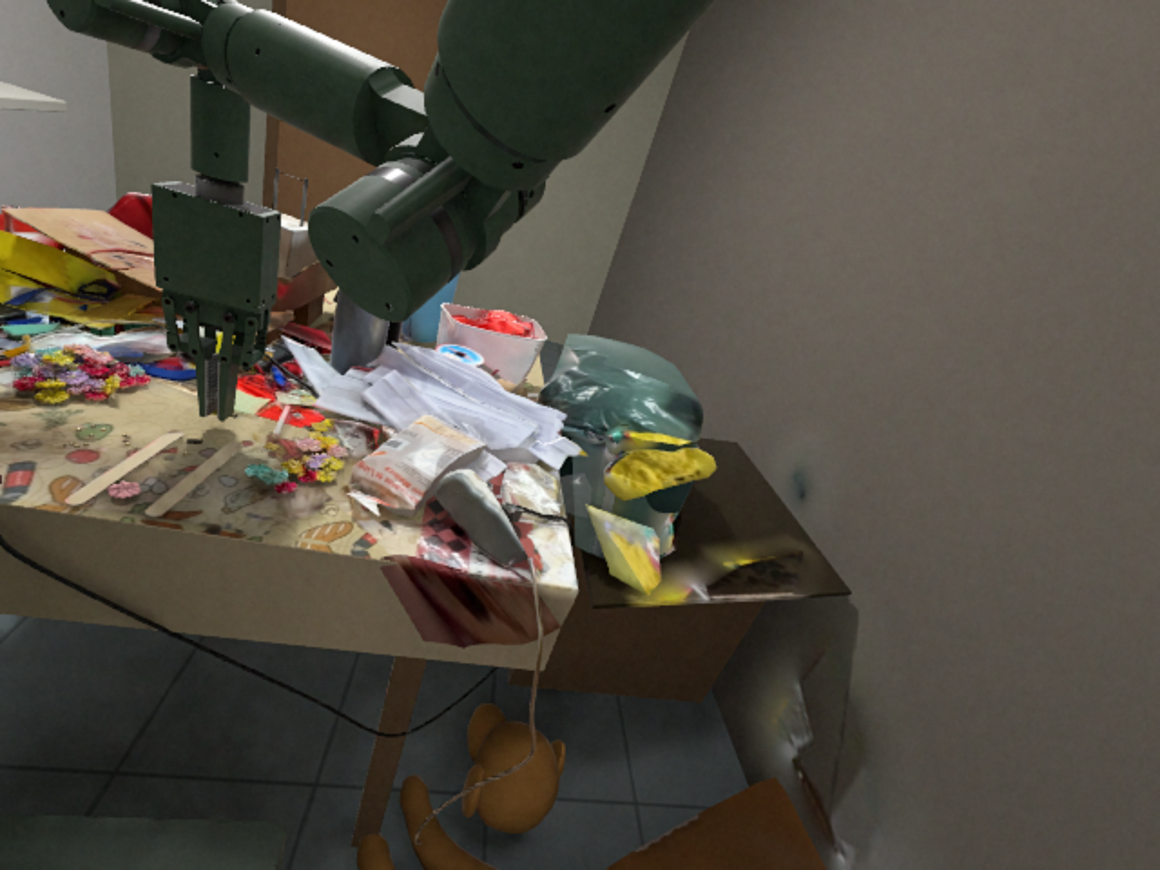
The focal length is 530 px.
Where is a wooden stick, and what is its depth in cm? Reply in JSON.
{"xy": [169, 437], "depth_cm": 55.7}
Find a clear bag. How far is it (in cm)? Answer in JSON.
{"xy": [571, 490], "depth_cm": 69.8}
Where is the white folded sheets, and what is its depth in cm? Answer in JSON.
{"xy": [497, 435], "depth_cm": 69.6}
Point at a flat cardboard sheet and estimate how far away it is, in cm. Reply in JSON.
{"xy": [67, 229], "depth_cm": 68.9}
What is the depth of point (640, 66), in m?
0.19
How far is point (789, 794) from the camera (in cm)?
118.2
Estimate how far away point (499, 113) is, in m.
0.21
